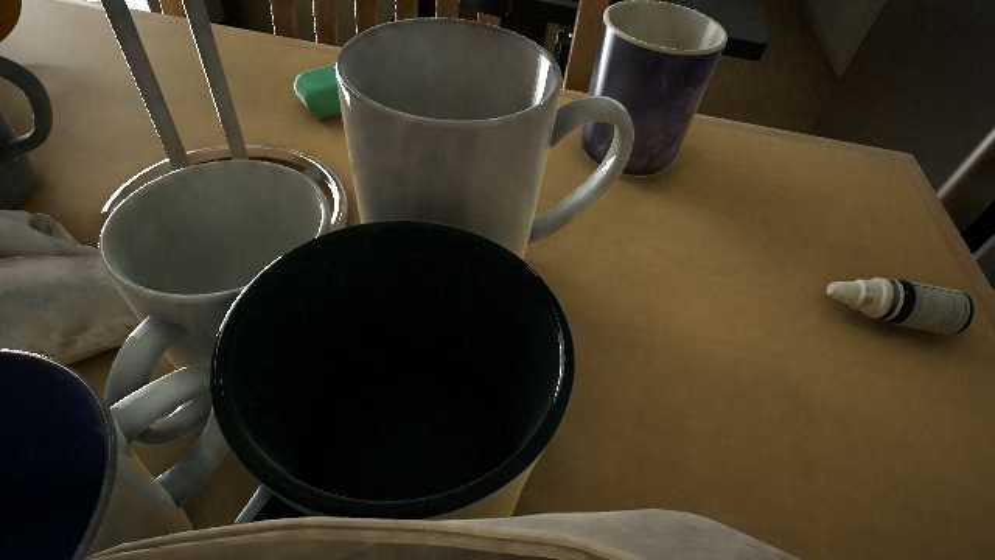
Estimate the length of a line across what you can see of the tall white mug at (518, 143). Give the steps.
Actual size ≈ 12.8 cm
Opposite edges: (340, 104), (624, 167)
Apparent size = √((624 - 340)² + (167 - 104)²) = 291 px
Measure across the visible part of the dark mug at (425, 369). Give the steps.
Actual size ≈ 10.1 cm
Opposite edges: (210, 374), (575, 366)
Apparent size = √((575 - 210)² + (374 - 366)²) = 365 px
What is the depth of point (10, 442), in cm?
16.9
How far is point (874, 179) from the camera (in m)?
0.405
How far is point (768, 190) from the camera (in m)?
0.382
